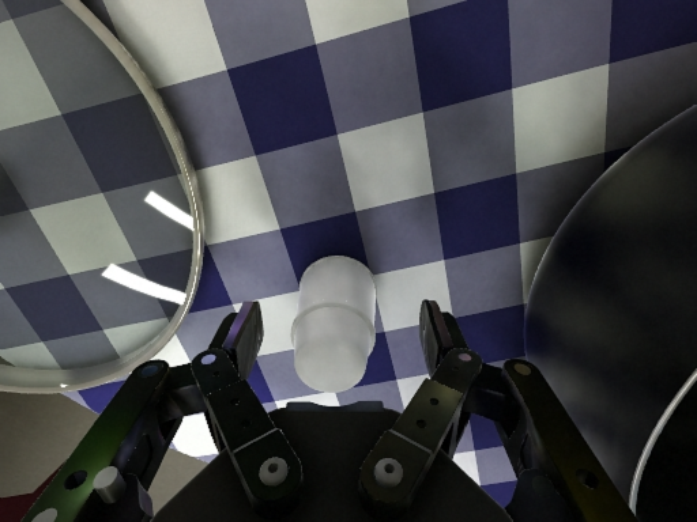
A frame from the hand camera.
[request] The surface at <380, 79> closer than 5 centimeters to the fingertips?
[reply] Nope.
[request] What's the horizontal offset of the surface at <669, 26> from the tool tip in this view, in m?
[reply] I'd say 0.147 meters to the right.
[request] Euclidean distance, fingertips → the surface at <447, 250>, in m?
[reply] Something like 0.071 meters.
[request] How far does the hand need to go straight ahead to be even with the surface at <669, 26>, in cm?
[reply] Close to 3.4 centimeters.
